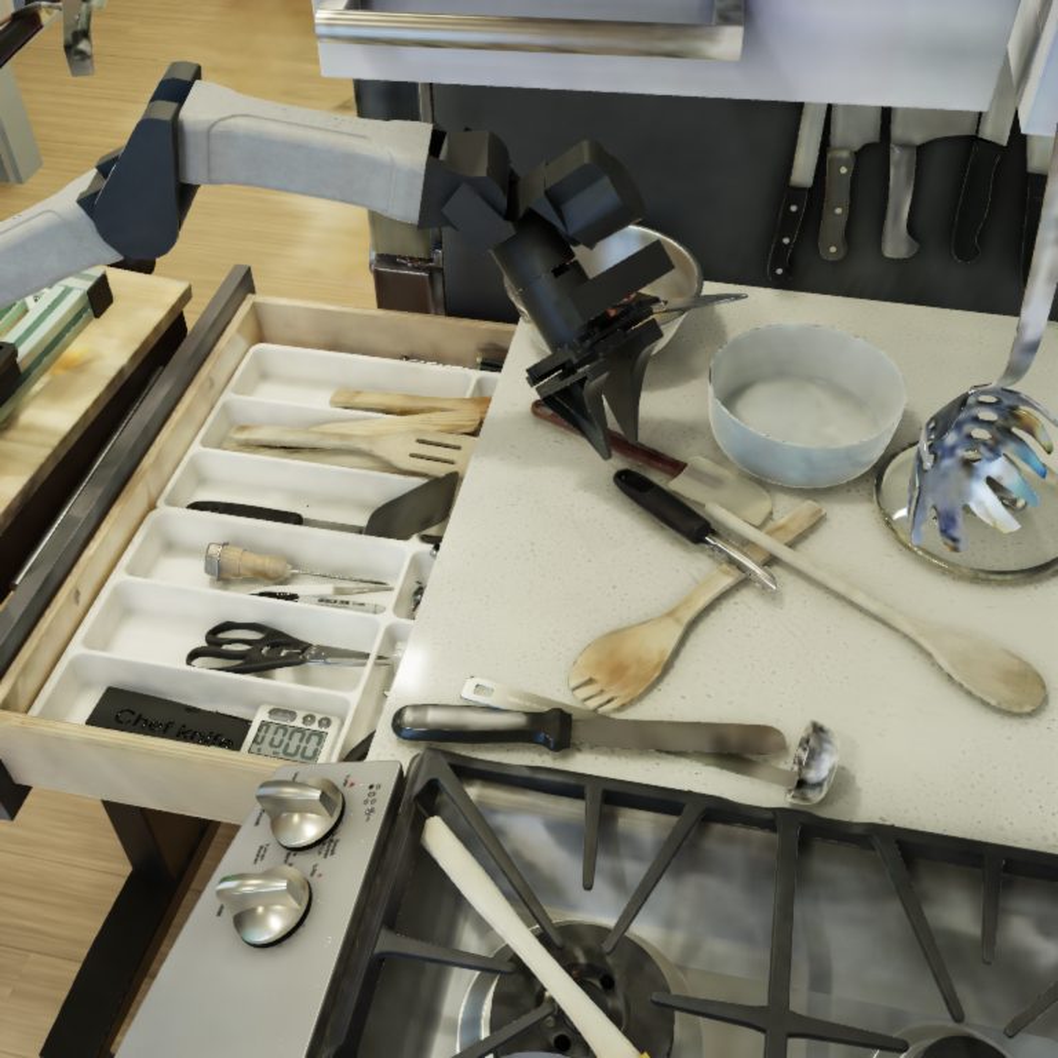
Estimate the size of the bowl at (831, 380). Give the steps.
True size ≈ 17.7 cm
Opposite edges: (709, 405), (906, 405)
Size in pixels = 906 − 709 = 197 px
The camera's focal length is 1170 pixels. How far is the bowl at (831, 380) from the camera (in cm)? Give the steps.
Distance = focal length × true size ÷ size in pixels = 1170 × 17.7 ÷ 197 = 105.1 cm
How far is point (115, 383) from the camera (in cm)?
122.0
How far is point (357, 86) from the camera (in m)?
1.232
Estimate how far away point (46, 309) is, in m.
1.232
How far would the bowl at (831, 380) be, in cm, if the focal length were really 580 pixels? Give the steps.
Distance = focal length × true size ÷ size in pixels = 580 × 17.7 ÷ 197 = 52.1 cm
